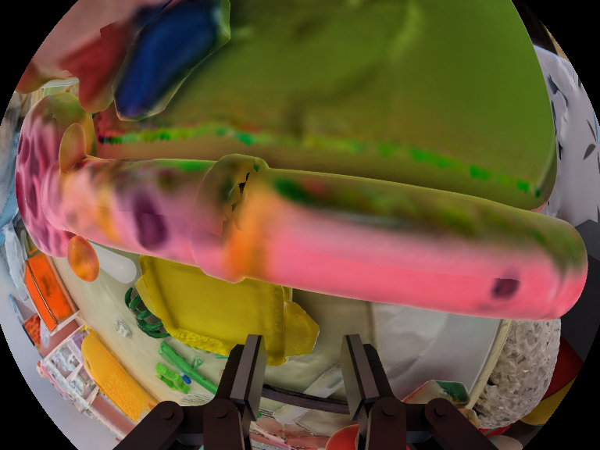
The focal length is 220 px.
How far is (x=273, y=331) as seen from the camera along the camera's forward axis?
0.119 metres

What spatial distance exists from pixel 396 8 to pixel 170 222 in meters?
0.077

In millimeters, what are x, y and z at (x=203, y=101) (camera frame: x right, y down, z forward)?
(-27, -35, 51)

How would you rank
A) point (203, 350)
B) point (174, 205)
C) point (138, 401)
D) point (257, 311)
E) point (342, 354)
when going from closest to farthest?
point (174, 205)
point (342, 354)
point (257, 311)
point (203, 350)
point (138, 401)

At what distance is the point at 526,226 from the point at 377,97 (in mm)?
45

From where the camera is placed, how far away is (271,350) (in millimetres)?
125

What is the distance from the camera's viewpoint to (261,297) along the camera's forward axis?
0.368 ft

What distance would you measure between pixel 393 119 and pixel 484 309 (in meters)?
0.048

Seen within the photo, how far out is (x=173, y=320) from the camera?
13.5 centimetres

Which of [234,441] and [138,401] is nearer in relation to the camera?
[234,441]

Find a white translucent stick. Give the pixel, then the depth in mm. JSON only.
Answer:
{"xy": [108, 264], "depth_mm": 115}

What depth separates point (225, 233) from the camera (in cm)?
3.3

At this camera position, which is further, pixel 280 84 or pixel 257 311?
pixel 257 311

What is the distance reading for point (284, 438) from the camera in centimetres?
18.6

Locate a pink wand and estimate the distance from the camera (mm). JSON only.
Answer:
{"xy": [402, 228], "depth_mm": 31}

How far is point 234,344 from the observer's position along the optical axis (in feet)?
0.424

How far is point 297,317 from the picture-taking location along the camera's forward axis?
99mm

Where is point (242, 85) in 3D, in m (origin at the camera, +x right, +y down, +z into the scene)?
(-0.015, -0.037, 0.048)

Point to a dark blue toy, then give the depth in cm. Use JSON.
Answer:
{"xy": [183, 27], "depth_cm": 3.3}

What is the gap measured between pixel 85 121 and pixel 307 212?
0.103m

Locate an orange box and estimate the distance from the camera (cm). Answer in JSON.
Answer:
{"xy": [69, 314], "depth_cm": 18.3}
